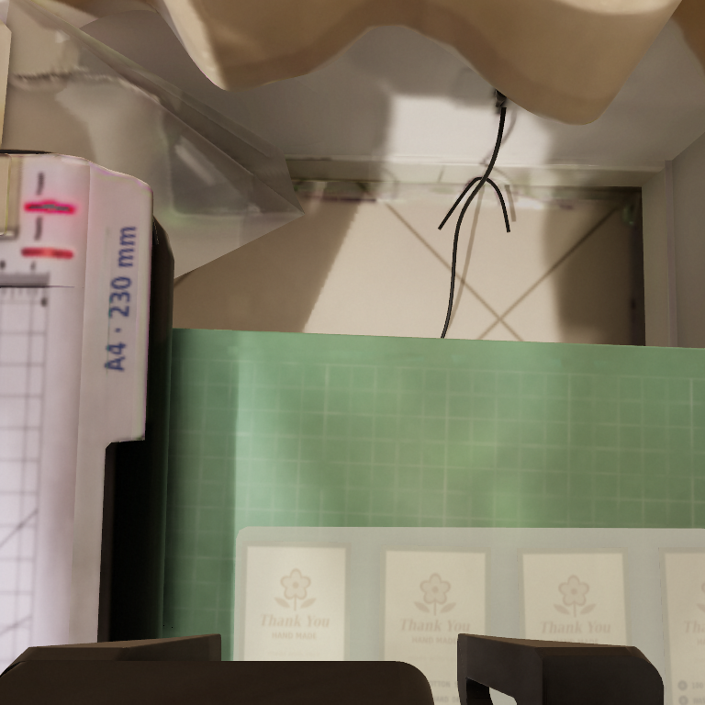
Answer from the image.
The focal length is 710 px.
<question>By what amount is the black power cord @ (502, 114) deeper than point (34, 630) in inches? A rough figure will do. Answer in a sentence.</question>
<answer>The distance from the camera to the black power cord @ (502, 114) exceeds that to point (34, 630) by 28in.</answer>
<question>If you measured straight from the black power cord @ (502, 114) to point (251, 486) with a ruler, what would you get in inches? A rough figure will do. Answer in a sentence.</question>
<answer>distance from the black power cord @ (502, 114) to point (251, 486) is roughly 31in</answer>
<question>Can you estimate how far point (34, 630) is from point (542, 27) in inches? A rough figure will do. Answer in a sentence.</question>
<answer>The distance from point (542, 27) to point (34, 630) is 23in.</answer>
